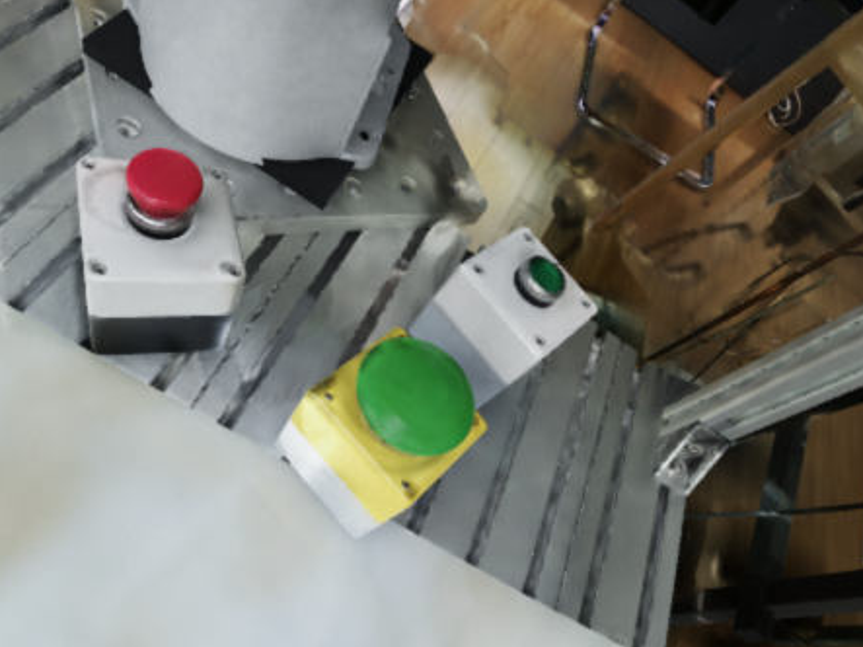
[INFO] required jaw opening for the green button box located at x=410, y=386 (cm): 7
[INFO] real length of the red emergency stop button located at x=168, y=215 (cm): 10
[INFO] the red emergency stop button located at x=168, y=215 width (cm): 7
